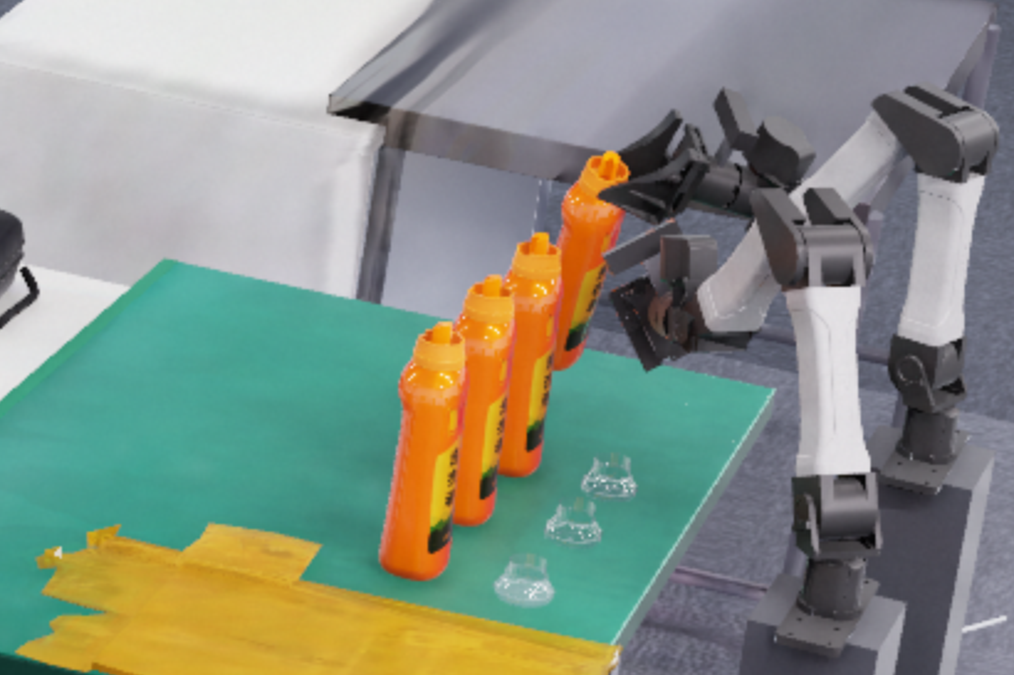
Can the hand, opened 0.087 feet, get around the clear cap at (520, 584)?
Answer:
nope
